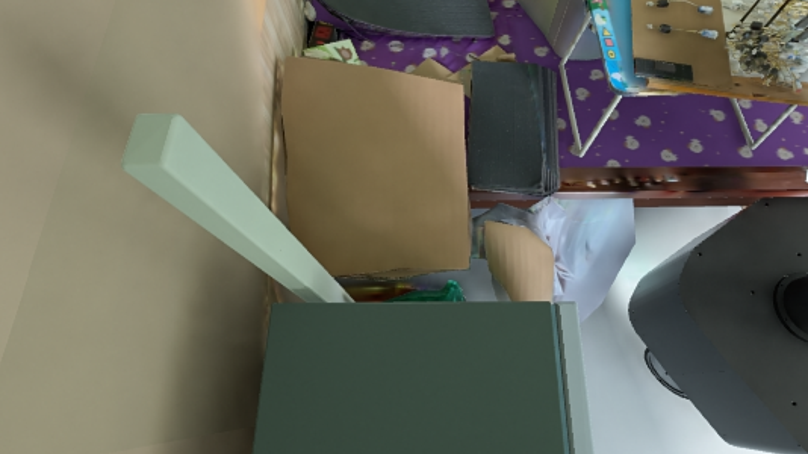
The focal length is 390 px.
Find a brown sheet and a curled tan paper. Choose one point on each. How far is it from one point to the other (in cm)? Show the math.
Brown sheet: pixel (377, 162), depth ~ 91.6 cm
Curled tan paper: pixel (515, 244), depth ~ 94.4 cm
Offset in the image plane ~ 38.1 cm
Depth offset = 94.4 - 91.6 = 2.8 cm
Straight-line distance = sqrt(offset in the image plane**2 + depth offset**2) = sqrt(38.1**2 + 2.8**2) = 38.2 cm
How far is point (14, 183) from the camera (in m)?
0.329
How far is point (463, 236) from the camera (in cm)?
91.3
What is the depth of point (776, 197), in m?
1.122
